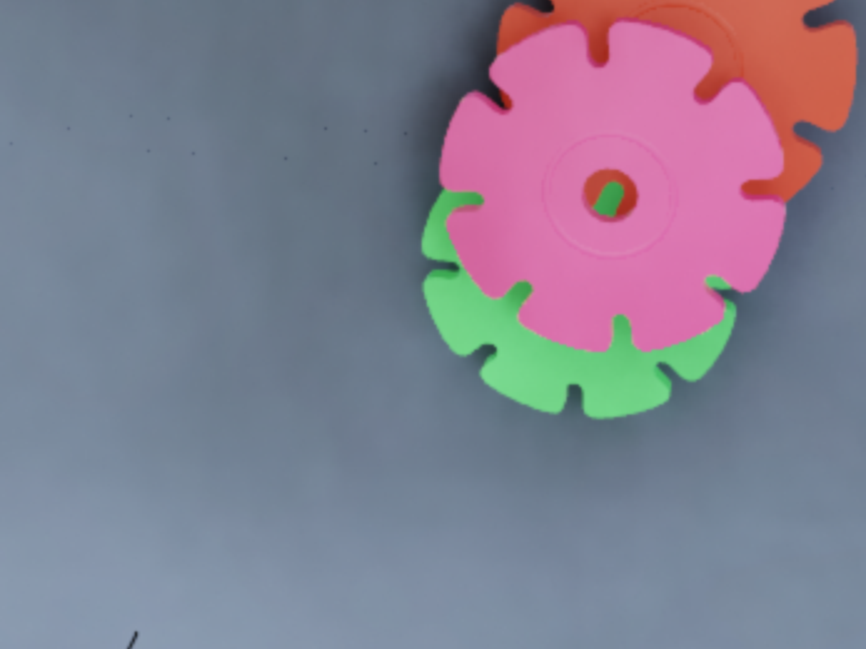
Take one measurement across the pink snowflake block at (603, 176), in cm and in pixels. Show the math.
Physical size ~ 2.9 cm
Edges: (489, 70), (709, 274)
Size in pixels = sqrt((709 - 489)**2 + (274 - 70)**2) = 300 px
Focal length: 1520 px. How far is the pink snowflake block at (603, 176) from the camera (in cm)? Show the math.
Distance from the camera = focal length * physical size / size in pixels = 1520 * 2.9 / 300 = 14.7 cm
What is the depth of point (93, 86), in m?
0.159
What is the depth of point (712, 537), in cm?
17.6
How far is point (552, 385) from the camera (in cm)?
16.5
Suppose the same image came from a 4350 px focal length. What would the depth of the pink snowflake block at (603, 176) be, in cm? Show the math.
Distance from the camera = focal length * physical size / size in pixels = 4350 * 2.9 / 300 = 42.0 cm
